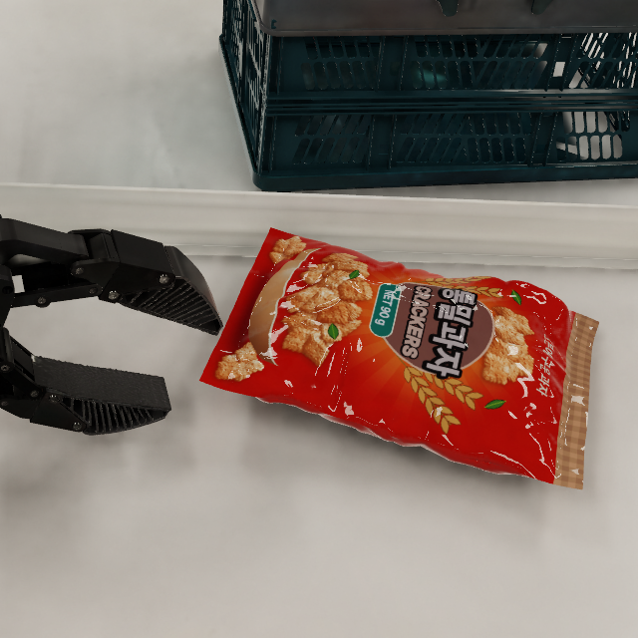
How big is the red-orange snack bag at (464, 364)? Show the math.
Physical span ≈ 21.4 cm
Opposite edges: (237, 299), (589, 400)
Apparent span = √((589 − 237)² + (400 − 299)²) = 366 px
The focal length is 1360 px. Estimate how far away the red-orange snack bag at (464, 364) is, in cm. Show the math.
Distance = focal length × physical span ÷ apparent span = 1360 × 21.4 ÷ 366 = 79.5 cm
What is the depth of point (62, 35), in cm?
109.2
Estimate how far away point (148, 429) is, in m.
0.773
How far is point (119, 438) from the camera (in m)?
0.766
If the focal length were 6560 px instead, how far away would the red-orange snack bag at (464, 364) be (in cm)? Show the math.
Distance = focal length × physical span ÷ apparent span = 6560 × 21.4 ÷ 366 = 383.6 cm
